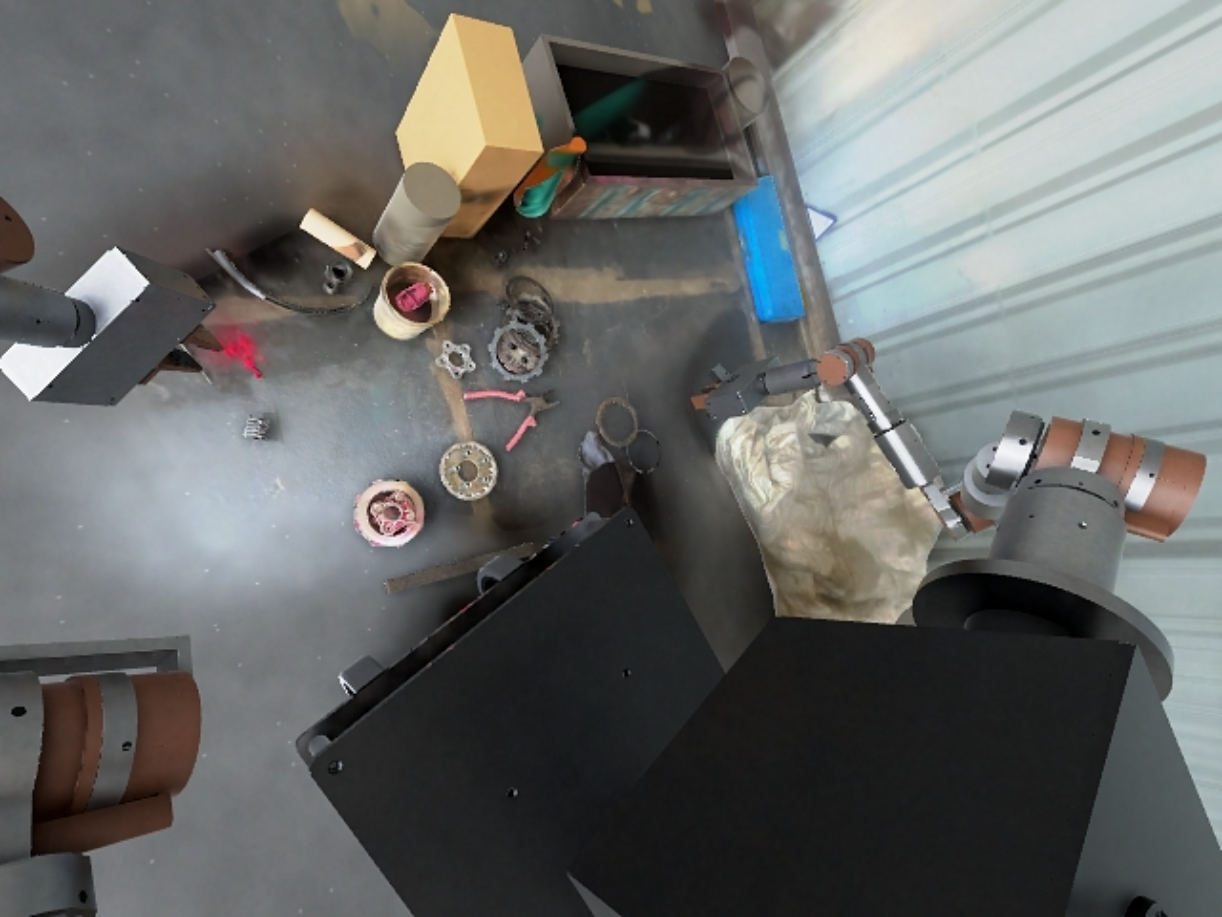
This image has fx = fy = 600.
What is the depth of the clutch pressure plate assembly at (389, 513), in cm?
92.6
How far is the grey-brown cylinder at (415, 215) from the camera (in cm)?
92.0
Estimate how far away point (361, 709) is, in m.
0.672
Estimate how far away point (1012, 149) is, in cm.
137.6
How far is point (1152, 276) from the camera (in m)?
1.234
